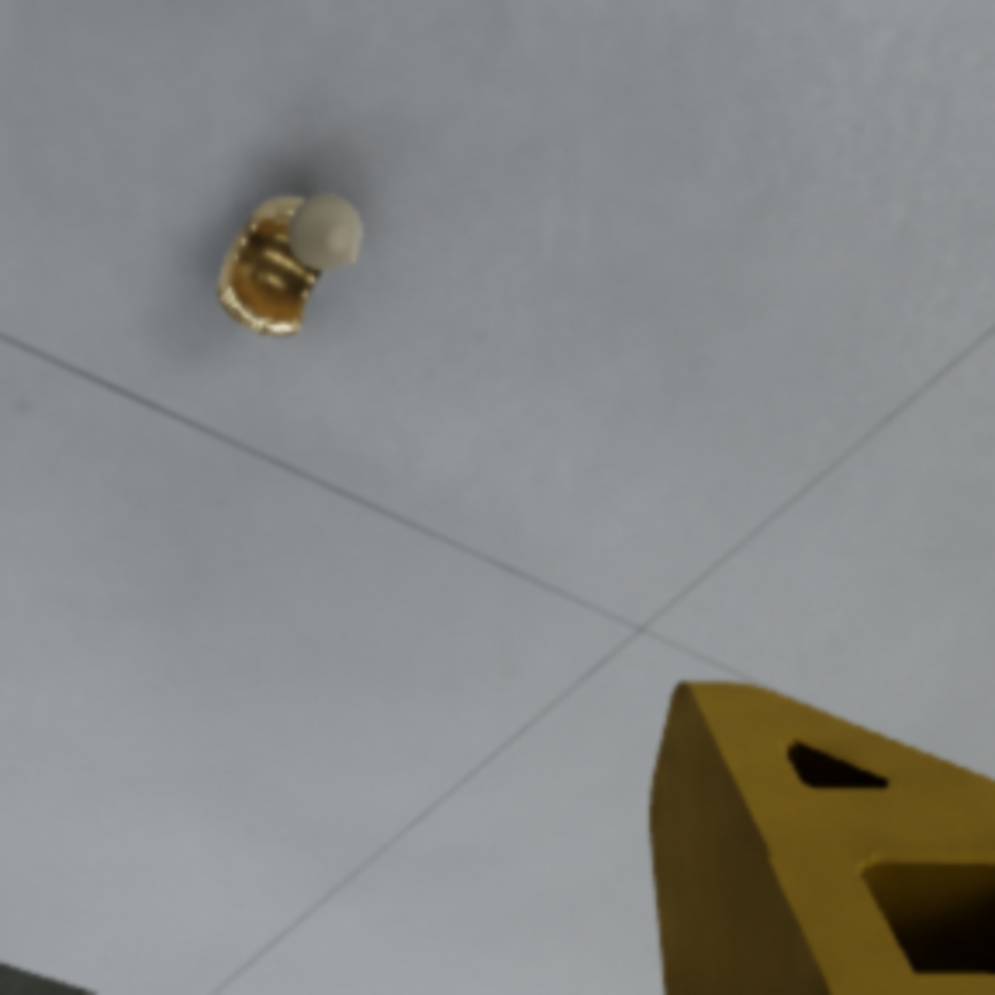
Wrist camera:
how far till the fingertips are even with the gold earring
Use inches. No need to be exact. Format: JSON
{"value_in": 2}

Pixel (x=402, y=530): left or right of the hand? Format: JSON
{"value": "right"}

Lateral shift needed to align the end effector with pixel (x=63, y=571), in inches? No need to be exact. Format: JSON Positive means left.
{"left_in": 1}

